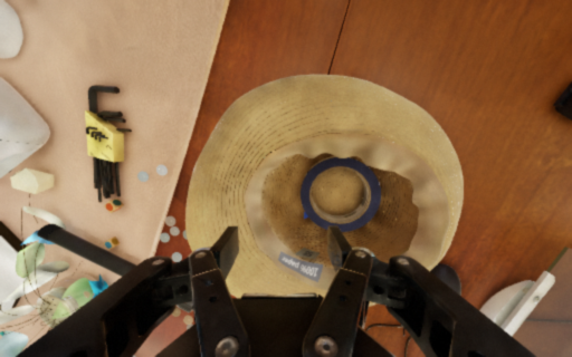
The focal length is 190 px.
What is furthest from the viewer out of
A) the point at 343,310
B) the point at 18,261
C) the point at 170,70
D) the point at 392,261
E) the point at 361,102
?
the point at 18,261

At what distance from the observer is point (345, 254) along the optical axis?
107 millimetres

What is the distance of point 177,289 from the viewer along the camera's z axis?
0.09 m

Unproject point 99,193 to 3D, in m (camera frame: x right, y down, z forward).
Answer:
(-0.329, 0.027, 0.340)

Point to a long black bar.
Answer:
(99, 253)

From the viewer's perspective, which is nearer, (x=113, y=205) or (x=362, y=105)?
(x=362, y=105)

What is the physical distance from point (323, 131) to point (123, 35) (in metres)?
0.35

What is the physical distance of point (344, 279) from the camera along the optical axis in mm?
75

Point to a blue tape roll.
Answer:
(360, 214)

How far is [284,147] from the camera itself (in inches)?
7.91

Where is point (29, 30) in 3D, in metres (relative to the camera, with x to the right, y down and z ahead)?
(-0.424, -0.245, 0.319)

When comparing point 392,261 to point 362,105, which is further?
point 362,105

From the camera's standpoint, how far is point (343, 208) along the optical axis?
0.980 feet

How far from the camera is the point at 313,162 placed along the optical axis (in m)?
0.29

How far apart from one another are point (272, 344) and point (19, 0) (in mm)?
600

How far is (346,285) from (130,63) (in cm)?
42.0

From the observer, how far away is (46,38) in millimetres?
317

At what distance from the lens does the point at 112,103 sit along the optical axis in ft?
1.06

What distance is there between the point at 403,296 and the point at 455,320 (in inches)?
1.28
